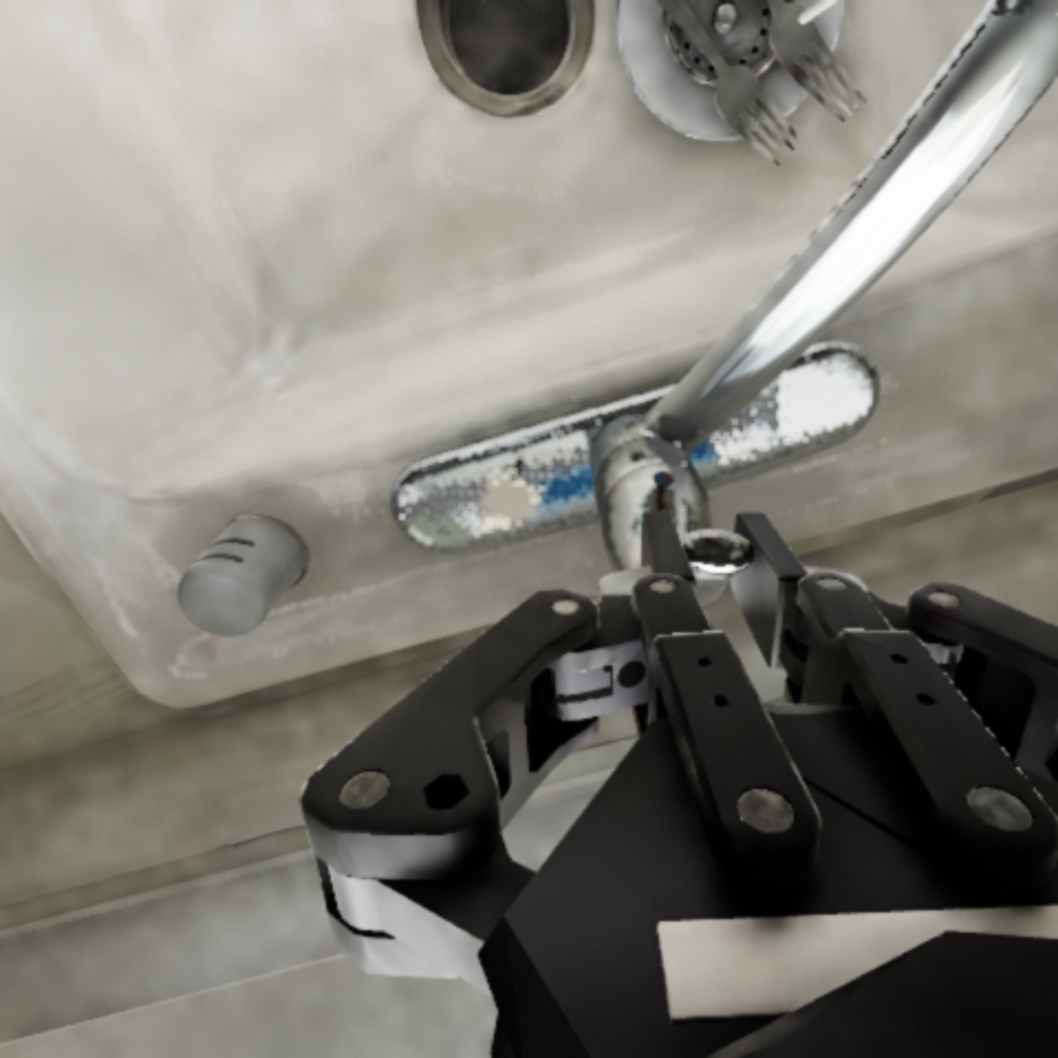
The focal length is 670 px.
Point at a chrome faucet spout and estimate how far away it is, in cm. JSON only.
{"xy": [898, 208], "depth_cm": 19.6}
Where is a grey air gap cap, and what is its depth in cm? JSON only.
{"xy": [267, 554], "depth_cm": 32.7}
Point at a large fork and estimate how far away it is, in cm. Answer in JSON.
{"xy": [801, 42], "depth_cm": 41.3}
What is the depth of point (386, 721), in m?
0.091
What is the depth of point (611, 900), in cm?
6.9
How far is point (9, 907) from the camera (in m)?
0.338
